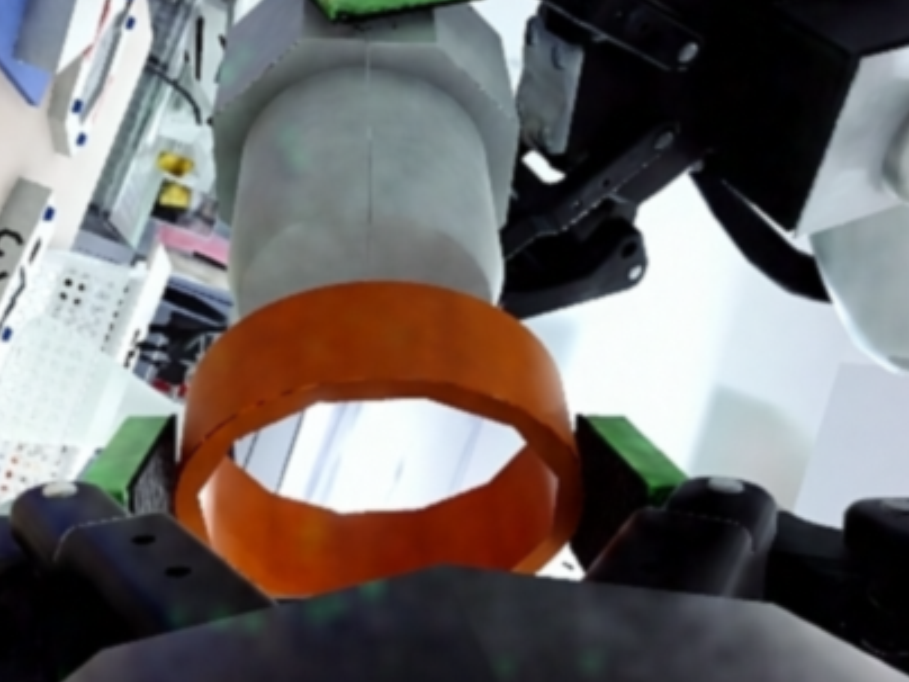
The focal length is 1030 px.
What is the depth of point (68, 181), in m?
0.810
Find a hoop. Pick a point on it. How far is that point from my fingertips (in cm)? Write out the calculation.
Where the fingertips would meet: pixel (371, 466), depth ≈ 17.9 cm
Hoop: pixel (219, 503), depth ≈ 17.8 cm
Forward = object depth − fingertip depth = 17.8 − 17.9 = -0.1 cm
Right of the fingertips ≈ -2.6 cm
Down from the fingertips ≈ 0.6 cm
Distance = √(forward² + right² + down²) = √((-0.1)² + (-2.6)² + 0.6²) = 2.7 cm
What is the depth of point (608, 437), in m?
0.156
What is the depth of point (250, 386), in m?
0.150
